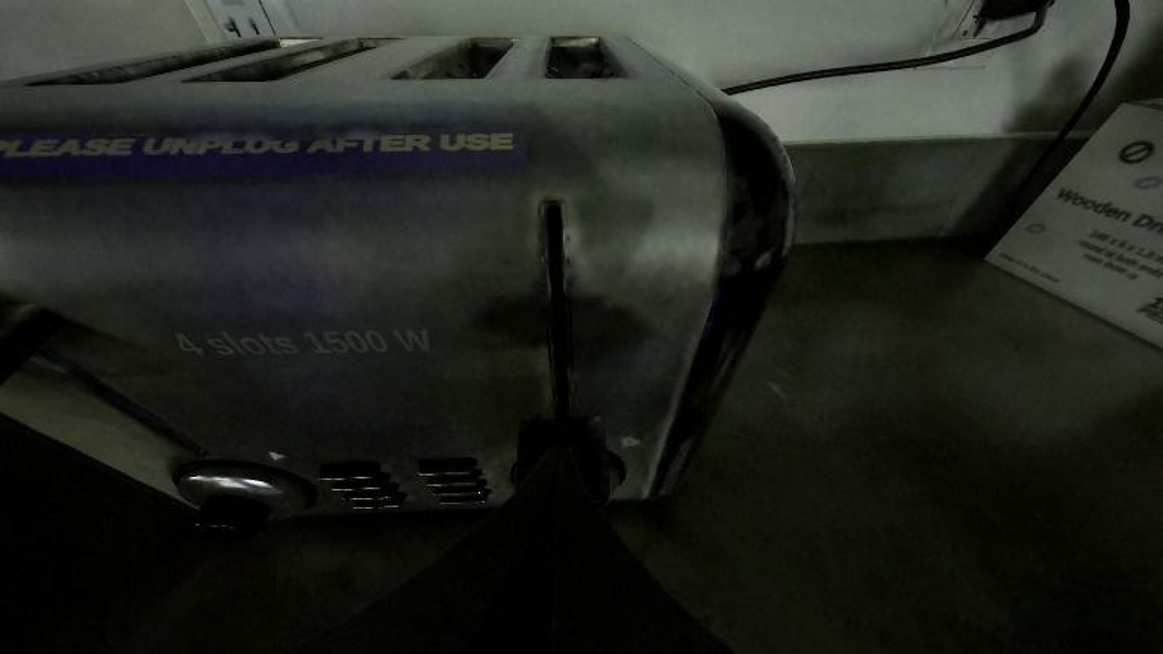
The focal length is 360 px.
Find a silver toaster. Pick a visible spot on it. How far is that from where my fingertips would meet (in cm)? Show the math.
Where the fingertips would meet: at (560, 453), depth ≈ 11.8 cm
Silver toaster: at (209, 233), depth ≈ 8.2 cm
Forward = object depth − fingertip depth = 8.2 − 11.8 = -3.6 cm
Right of the fingertips ≈ -7.8 cm
Down from the fingertips ≈ -6.2 cm
Total distance = √(forward² + right² + down²) = √((-3.6)² + (-7.8)² + (-6.2)²) = 10.6 cm
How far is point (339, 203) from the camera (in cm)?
8.2
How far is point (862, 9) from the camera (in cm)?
28.1
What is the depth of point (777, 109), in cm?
32.5
